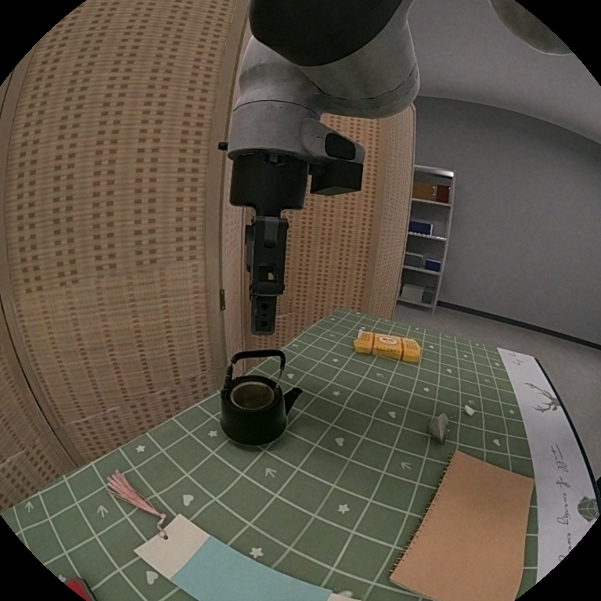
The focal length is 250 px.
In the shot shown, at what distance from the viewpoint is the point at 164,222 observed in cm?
36.6

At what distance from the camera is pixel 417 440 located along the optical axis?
0.300 metres

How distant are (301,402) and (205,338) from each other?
0.231 meters

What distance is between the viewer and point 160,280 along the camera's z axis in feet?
1.286

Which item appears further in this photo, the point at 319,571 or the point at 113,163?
the point at 113,163

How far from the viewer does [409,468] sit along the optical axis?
25.5cm

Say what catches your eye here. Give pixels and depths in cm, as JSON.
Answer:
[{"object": "tea bag", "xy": [435, 428], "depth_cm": 29.4}, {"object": "yellow snack box", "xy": [408, 348], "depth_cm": 52.1}, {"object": "black teapot", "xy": [264, 422], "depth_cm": 26.9}, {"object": "brown spiral notebook", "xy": [472, 529], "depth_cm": 14.7}]

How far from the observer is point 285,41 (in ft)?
0.291

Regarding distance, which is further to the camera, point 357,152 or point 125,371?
point 125,371

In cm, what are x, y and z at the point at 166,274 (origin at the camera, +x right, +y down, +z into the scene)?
(-23.1, -4.5, 39.5)

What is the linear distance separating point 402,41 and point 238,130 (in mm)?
151

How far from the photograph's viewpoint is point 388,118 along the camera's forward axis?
2.386 feet

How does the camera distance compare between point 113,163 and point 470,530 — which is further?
point 113,163

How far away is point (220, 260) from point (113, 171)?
0.844 ft

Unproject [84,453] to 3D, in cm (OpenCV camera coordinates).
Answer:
(-49.2, 34.9, 35.4)

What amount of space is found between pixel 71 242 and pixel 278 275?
1.180 feet

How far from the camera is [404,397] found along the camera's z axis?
0.394 metres

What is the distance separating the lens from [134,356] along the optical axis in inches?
15.57
